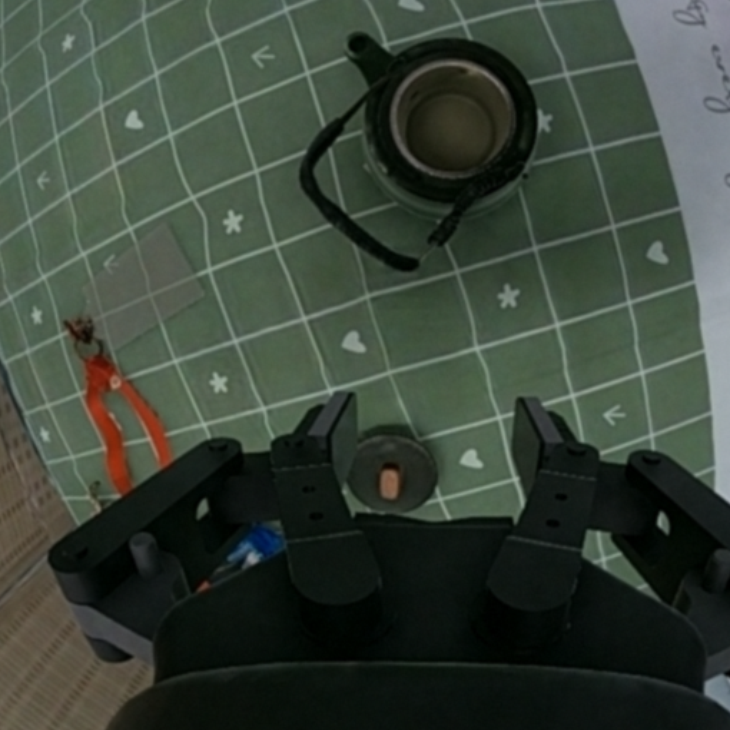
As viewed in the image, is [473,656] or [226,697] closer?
[226,697]

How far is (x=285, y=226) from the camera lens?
0.883ft

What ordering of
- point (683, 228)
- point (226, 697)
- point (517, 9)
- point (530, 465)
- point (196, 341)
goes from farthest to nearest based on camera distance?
1. point (196, 341)
2. point (683, 228)
3. point (517, 9)
4. point (530, 465)
5. point (226, 697)

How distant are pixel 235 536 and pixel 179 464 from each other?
23 mm

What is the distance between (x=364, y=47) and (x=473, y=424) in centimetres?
22.3

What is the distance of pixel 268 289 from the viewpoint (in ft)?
0.93

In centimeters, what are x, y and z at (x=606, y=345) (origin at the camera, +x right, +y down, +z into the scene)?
(14.5, -1.0, 26.0)

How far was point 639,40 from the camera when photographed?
0.655 feet

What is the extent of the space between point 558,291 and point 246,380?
0.661 ft

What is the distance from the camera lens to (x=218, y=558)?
104 millimetres

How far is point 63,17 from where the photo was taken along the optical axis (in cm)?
24.7

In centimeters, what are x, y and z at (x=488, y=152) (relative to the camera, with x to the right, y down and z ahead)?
(6.4, -11.2, 22.6)

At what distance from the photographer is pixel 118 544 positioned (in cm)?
7.5

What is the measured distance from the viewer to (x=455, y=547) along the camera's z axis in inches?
3.08

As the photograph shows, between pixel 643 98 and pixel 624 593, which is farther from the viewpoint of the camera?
pixel 643 98

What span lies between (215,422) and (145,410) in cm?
5.7

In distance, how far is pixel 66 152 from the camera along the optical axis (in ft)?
0.91
